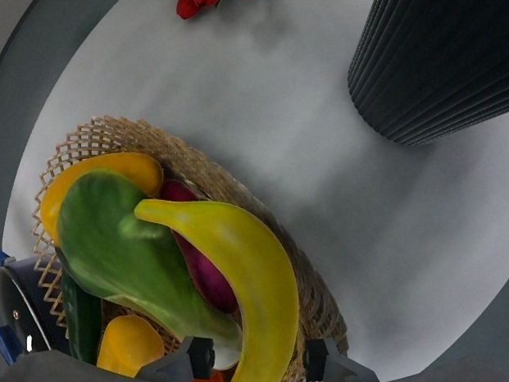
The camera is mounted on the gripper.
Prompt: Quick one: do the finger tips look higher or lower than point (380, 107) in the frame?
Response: In the frame, the finger tips appear lower than point (380, 107).

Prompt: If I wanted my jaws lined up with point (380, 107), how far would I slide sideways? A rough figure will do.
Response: For point (380, 107): 8 centimetres right.

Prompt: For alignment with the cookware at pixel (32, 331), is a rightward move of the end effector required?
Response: No

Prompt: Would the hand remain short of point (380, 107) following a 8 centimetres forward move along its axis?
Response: No

